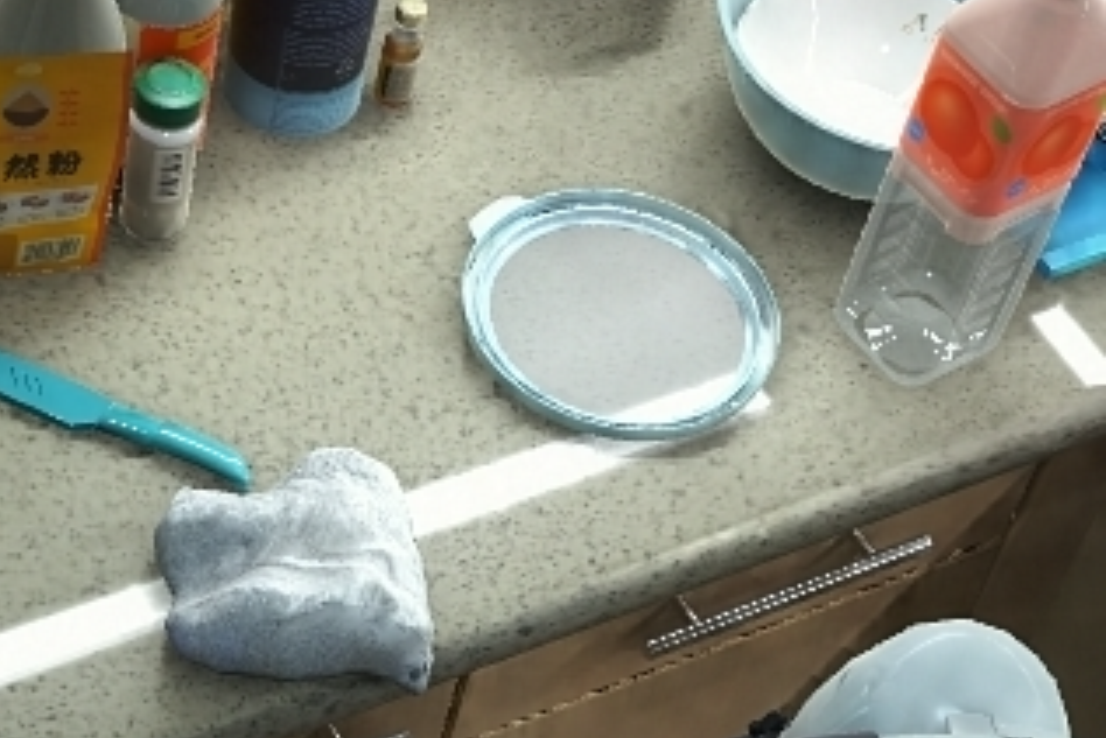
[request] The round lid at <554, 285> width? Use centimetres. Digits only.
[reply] 19
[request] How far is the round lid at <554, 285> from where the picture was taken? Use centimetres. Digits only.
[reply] 194
